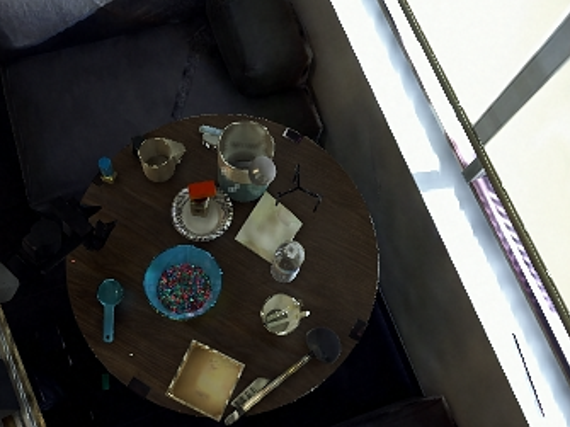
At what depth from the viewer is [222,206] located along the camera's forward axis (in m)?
1.44

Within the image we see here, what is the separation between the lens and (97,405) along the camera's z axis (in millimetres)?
2224

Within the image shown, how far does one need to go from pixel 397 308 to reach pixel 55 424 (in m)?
1.39

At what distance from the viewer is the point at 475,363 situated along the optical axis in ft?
5.70

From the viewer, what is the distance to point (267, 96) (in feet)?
7.60

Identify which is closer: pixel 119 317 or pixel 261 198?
pixel 119 317

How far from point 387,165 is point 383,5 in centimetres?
52.7

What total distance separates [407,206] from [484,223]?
0.24 m

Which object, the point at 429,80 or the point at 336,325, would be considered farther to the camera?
the point at 429,80

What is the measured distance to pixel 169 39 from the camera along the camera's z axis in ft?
7.75

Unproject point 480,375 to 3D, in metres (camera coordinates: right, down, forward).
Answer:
(0.576, 0.477, 1.730)

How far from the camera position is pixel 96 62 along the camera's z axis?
7.535 feet

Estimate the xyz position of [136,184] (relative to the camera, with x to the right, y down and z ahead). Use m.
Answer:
(-0.377, -0.074, 1.457)

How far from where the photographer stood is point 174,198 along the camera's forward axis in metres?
1.45

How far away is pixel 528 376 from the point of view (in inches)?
62.45

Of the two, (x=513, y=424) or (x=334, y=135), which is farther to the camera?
(x=334, y=135)

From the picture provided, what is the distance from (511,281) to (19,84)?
1923 mm
